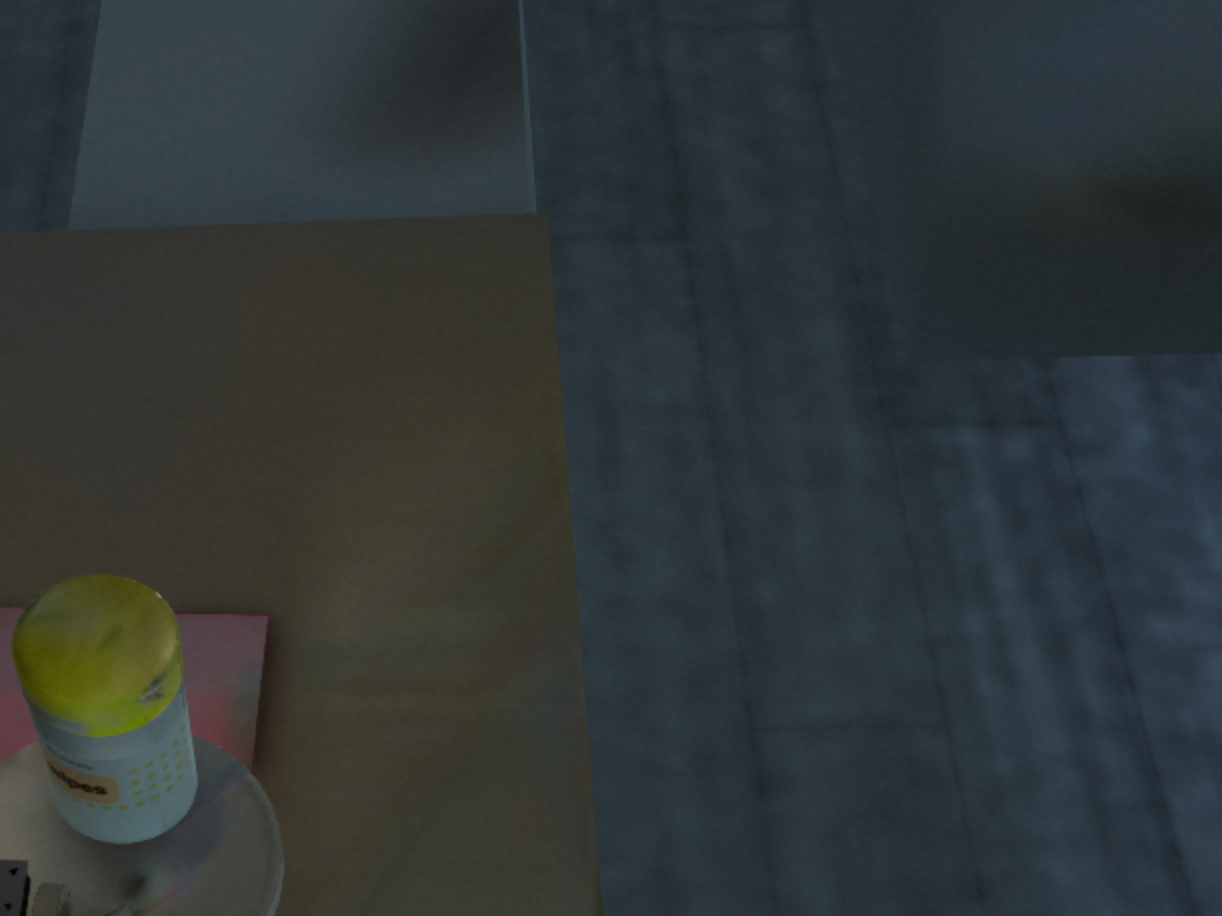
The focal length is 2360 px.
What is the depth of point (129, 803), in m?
1.198
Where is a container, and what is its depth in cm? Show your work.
Position in the image: (131, 783)
Edge pixels: (48, 781), (193, 752)
Size in the image = √((193 − 48)² + (781 − 752)²) = 148 px
Actual size ≈ 7.6 cm
Distance = focal length × actual size / size in the image = 2360 × 7.6 / 148 = 121.2 cm
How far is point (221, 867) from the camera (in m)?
1.216
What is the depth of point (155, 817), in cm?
121.5
